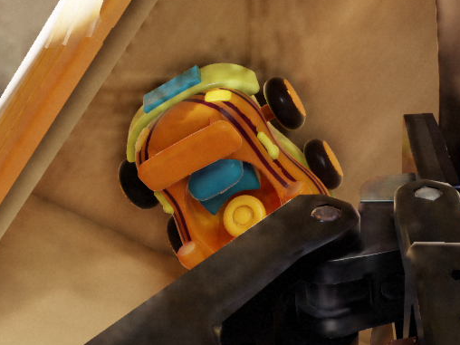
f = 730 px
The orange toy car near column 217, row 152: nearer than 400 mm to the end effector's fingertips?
yes
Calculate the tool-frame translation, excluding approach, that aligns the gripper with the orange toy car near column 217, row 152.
left 75 mm and down 66 mm
